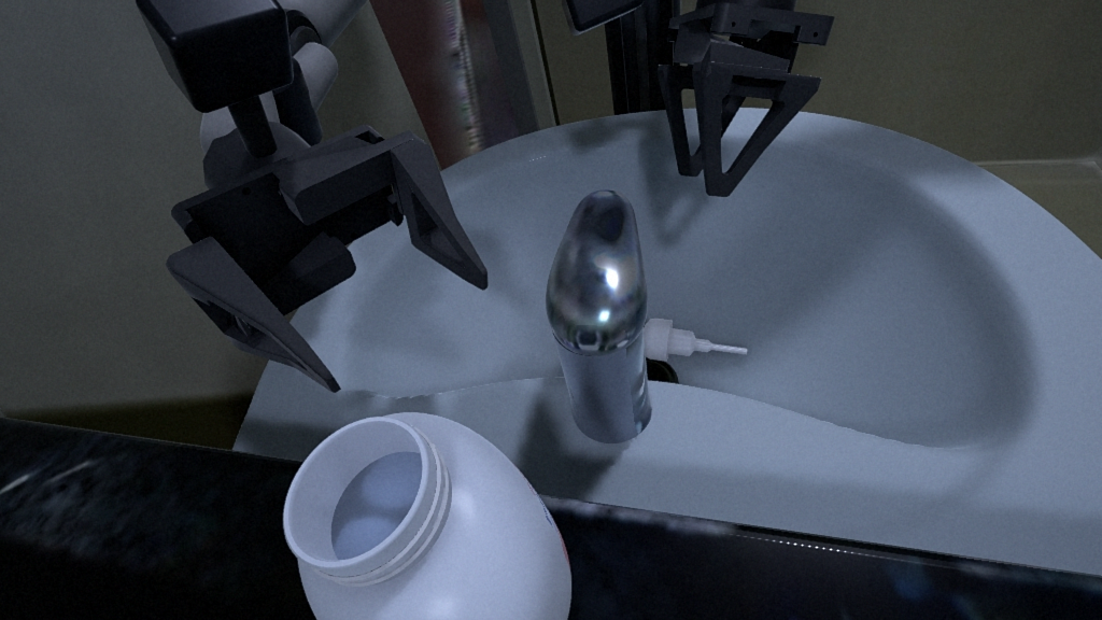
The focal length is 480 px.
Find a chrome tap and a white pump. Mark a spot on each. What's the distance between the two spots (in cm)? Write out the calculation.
Chrome tap: at (601, 398), depth ≈ 25.7 cm
White pump: at (658, 333), depth ≈ 46.8 cm
Gap in the image plane ≈ 8.2 cm
Depth gap = 46.8 - 25.7 = 21.1 cm
Straight-line distance = √(gap in the image plane² + depth gap²) = √(8.2² + 21.1²) = 22.6 cm
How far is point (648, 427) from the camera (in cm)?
29.7
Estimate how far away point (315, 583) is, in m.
0.115
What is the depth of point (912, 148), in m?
0.409
